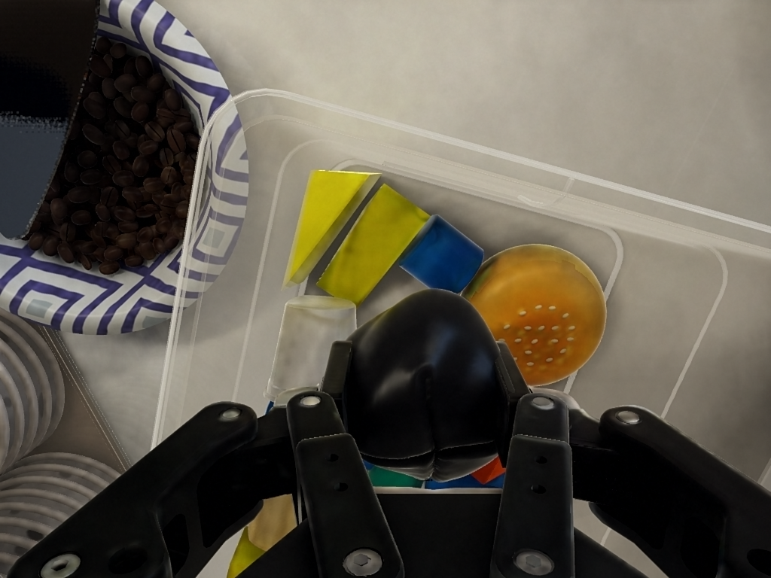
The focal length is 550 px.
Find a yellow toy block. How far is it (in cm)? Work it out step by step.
Pixel: (397, 215)
Opposite edges: (349, 231), (391, 264)
Span in the image = sqrt((391 - 349)**2 + (264 - 231)**2) = 53 px
Real span ~ 2.5 cm
Distance from the camera = focal length * real span / span in the image = 550 * 2.5 / 53 = 25.9 cm
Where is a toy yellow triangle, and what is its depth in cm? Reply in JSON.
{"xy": [342, 196], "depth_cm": 23.9}
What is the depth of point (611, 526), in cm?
13.0
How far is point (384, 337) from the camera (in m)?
0.156
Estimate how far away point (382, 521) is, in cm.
9.0
